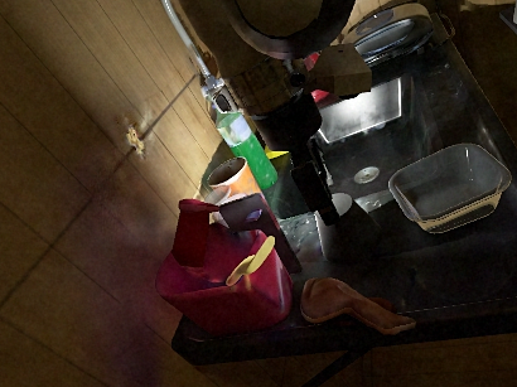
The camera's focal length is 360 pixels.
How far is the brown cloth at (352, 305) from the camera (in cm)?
41.5
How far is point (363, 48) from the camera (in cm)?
93.0
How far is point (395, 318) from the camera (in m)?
0.394
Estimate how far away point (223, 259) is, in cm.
54.8
